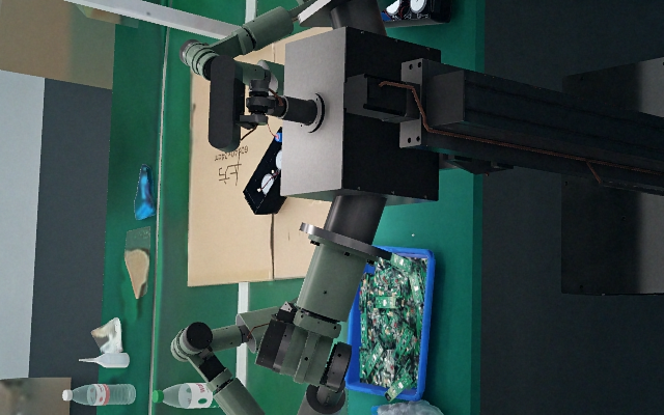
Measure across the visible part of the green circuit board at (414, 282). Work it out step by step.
Physical size: about 7.7 cm
Opposite edges: (412, 269), (419, 303)
Size in pixels = sqrt((419 - 412)^2 + (303 - 269)^2) = 35 px
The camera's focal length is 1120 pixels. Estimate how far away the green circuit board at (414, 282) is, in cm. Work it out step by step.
Distance = focal length * physical size / size in pixels = 1120 * 7.7 / 35 = 246.4 cm
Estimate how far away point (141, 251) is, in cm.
341.4
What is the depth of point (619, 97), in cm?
260.3
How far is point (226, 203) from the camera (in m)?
3.068
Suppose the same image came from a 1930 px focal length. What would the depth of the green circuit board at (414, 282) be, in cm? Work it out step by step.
Distance = focal length * physical size / size in pixels = 1930 * 7.7 / 35 = 424.6 cm
